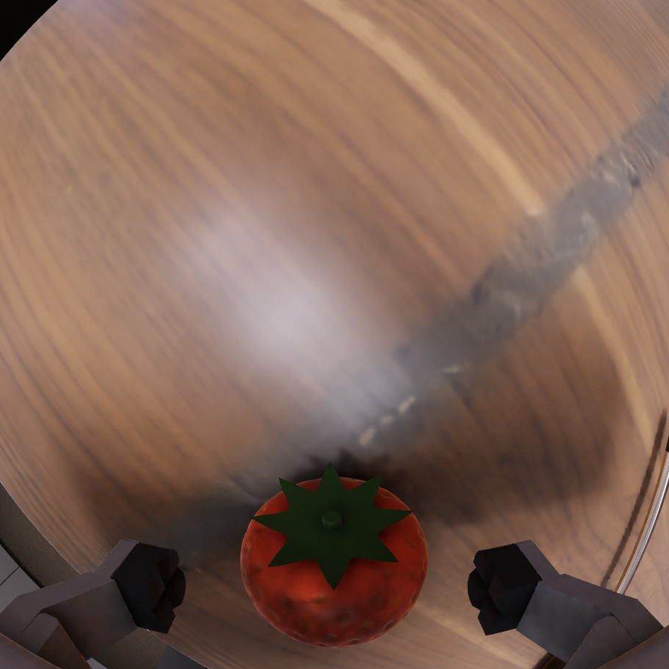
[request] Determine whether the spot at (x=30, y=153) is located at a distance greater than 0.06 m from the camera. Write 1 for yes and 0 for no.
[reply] 1
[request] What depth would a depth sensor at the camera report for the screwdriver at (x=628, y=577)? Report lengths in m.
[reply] 0.086 m
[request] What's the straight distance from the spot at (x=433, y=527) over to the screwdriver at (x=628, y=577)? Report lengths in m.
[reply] 0.109 m
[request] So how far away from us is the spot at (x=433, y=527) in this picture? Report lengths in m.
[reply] 0.093 m
